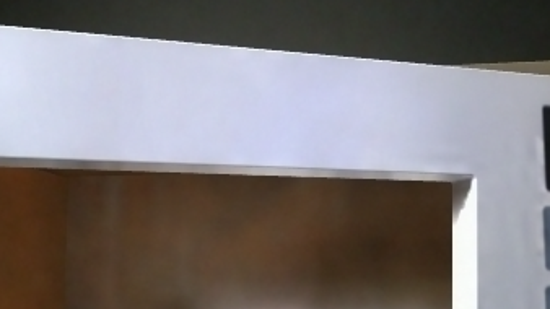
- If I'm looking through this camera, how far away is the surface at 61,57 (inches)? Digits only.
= 3.4
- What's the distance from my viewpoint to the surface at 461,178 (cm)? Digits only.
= 10.1
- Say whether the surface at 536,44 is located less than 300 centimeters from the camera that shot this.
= yes
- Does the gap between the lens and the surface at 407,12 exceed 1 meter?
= yes
